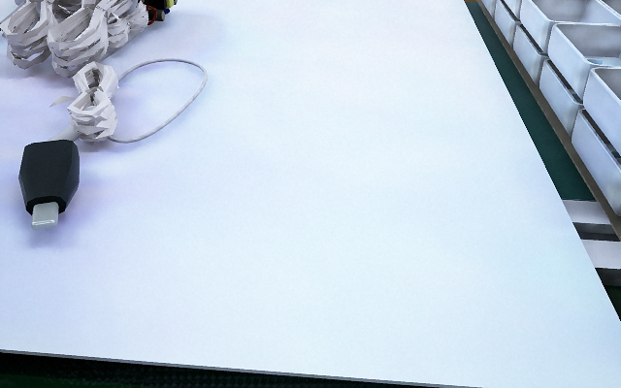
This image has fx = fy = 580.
Along the camera's viewing axis, the spot at pixel 59,176 is 19.6 cm out.
Along the camera's viewing axis, the spot at pixel 39,95 is 28.1 cm out.
Along the camera's viewing axis, the spot at pixel 501,73 is 32.5 cm out.
